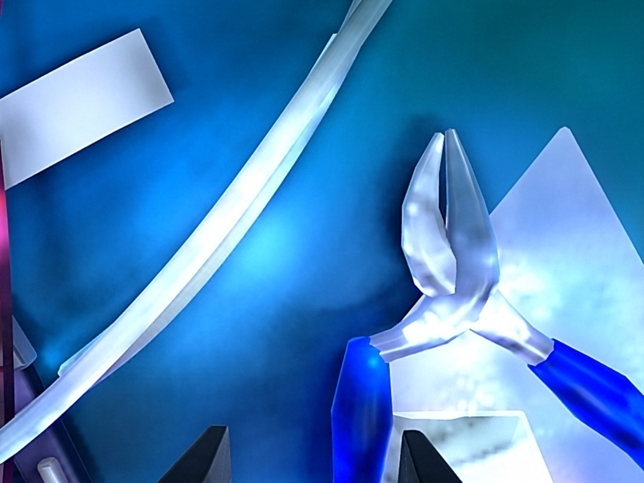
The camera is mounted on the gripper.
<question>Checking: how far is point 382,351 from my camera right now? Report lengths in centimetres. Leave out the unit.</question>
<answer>11.2</answer>
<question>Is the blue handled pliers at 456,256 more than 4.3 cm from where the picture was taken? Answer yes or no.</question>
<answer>Yes.</answer>
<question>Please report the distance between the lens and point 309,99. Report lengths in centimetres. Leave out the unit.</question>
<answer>9.4</answer>
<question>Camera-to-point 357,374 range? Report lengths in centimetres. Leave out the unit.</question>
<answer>11.2</answer>
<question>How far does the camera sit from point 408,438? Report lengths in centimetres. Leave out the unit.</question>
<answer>10.0</answer>
